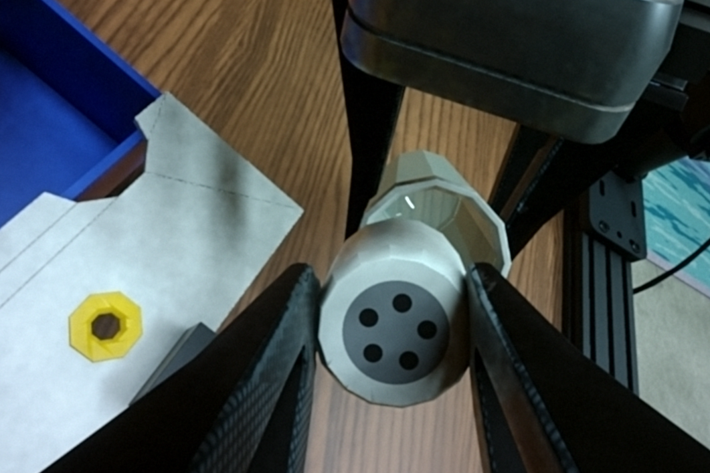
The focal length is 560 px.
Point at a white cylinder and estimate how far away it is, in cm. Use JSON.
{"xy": [416, 293], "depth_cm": 9.7}
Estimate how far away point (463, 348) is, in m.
0.098
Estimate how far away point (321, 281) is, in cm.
31.3
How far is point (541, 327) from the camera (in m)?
0.074
